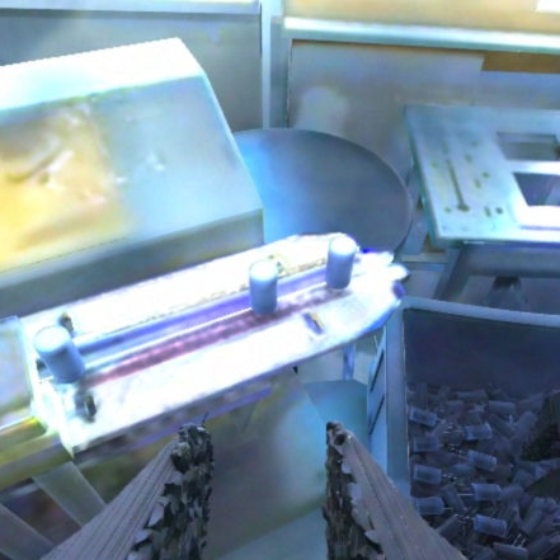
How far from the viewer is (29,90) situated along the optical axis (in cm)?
26.9

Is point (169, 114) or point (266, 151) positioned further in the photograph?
point (266, 151)

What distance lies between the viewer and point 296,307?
240 mm

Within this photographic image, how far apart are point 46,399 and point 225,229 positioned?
13.8 cm

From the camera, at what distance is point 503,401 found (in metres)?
0.509

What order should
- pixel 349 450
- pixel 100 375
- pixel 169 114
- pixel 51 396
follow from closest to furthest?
pixel 349 450, pixel 51 396, pixel 100 375, pixel 169 114

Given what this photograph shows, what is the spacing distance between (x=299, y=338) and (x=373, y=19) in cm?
65.6

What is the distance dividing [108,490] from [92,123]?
19.6cm

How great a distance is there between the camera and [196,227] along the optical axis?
0.827 ft

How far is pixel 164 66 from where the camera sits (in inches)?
11.38

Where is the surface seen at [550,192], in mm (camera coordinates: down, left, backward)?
(-162, -505, -904)

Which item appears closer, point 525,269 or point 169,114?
point 169,114

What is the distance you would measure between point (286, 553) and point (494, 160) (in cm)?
60.8

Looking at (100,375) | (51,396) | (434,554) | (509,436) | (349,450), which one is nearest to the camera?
(434,554)

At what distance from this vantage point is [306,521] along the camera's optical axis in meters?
0.296

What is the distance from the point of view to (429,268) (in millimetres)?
1102

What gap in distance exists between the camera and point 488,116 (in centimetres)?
79.0

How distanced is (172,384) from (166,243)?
7.8 cm

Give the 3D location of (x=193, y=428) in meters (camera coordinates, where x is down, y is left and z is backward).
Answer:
(0.026, 0.015, -0.085)

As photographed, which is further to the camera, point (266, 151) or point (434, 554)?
point (266, 151)

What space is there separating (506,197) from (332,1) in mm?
368

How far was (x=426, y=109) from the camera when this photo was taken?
80.0 centimetres

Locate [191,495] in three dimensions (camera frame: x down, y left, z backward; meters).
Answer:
(0.036, 0.015, -0.080)
